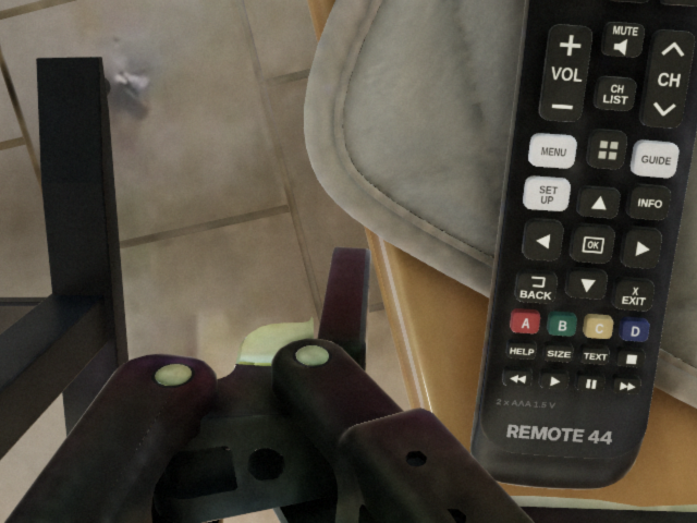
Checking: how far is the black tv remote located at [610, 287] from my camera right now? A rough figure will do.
21 centimeters.
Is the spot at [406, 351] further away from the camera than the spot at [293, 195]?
No.
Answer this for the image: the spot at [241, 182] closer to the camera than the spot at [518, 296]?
No.
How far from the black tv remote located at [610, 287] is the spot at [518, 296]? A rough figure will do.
2 centimeters.
